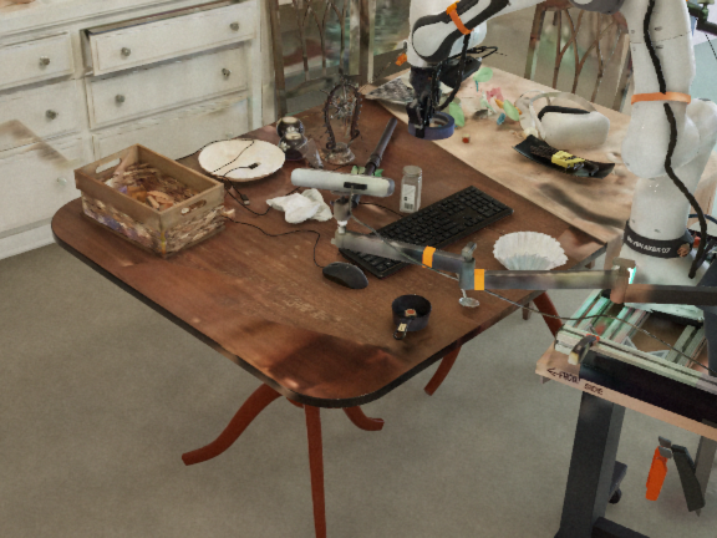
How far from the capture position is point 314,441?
8.655 feet

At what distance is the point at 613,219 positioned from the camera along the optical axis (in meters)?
2.583

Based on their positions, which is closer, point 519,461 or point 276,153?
point 276,153

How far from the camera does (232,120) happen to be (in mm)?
4174

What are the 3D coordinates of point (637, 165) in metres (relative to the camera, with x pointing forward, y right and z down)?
(1.963, 0.509, -0.189)

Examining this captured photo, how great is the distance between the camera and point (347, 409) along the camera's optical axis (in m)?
2.891

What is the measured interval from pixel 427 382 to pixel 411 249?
1.508 meters

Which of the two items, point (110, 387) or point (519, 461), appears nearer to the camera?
point (519, 461)

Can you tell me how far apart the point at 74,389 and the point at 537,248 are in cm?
151.7

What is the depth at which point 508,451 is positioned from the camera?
3017 mm

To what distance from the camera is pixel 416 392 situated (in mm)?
3227

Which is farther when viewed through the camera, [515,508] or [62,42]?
[62,42]

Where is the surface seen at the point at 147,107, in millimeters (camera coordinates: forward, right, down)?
(3910, -768, -587)

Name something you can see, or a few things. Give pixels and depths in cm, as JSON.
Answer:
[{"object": "curved black tray", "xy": [604, 172], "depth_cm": 275.0}, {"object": "chair", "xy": [276, 47], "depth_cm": 375.2}, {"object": "wicker wooden crate", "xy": [163, 240], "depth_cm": 235.9}, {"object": "black keyboard", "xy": [467, 202], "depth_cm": 259.7}]

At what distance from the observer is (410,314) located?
2.187 m

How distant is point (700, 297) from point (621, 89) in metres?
1.849

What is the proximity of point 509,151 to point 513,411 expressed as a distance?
0.790 metres

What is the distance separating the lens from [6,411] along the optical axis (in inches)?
121.96
